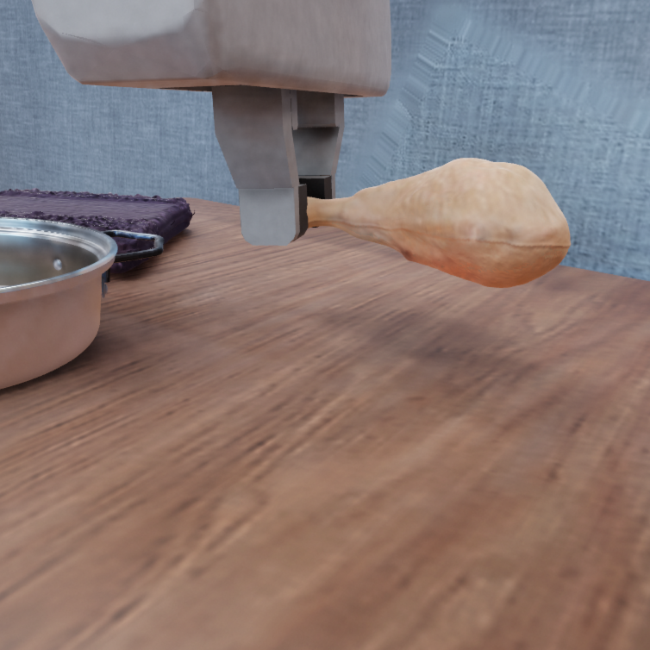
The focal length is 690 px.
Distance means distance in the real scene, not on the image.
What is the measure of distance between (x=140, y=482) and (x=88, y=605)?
1.44 inches

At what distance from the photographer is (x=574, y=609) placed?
4.72 inches

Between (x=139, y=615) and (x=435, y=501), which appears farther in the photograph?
(x=435, y=501)

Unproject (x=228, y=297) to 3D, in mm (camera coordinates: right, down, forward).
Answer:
(-39, -11, 277)

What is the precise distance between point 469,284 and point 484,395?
0.405 feet

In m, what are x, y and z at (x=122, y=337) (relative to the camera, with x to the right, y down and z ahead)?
(-0.067, 0.004, 0.231)

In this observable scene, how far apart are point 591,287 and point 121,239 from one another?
0.704 feet

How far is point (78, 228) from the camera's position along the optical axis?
242mm

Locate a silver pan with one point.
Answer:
(42, 306)

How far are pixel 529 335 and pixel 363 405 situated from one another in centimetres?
9.1

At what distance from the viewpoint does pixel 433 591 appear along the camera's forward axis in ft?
0.402

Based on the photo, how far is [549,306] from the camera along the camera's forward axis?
289mm

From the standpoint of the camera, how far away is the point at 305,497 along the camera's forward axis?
14.8 cm

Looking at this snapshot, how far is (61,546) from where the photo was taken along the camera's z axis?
0.426 feet

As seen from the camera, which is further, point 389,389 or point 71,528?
point 389,389

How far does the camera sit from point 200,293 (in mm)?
281

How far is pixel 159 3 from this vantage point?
12.6cm

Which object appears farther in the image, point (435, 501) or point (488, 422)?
point (488, 422)
